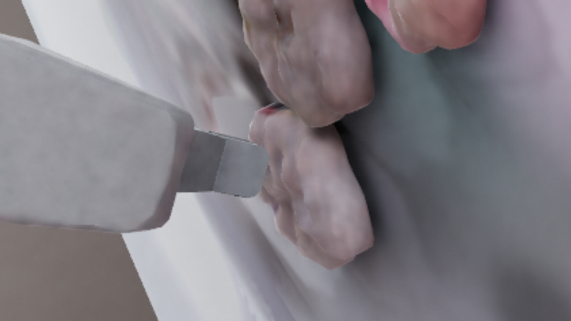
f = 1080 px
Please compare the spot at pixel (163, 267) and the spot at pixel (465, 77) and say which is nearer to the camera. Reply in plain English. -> Looks like the spot at pixel (465, 77).
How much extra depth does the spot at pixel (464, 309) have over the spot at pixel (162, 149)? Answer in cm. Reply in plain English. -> That's about 7.5 cm.
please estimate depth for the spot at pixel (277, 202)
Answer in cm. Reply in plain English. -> That's 43.2 cm.
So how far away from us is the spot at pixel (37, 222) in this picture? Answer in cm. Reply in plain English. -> 28.2 cm or so.
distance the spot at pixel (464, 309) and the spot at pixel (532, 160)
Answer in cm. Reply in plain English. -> Approximately 8.7 cm.
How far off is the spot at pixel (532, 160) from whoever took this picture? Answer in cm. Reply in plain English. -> It's about 29.5 cm away.
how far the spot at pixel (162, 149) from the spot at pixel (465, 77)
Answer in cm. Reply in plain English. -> They're about 8.7 cm apart.
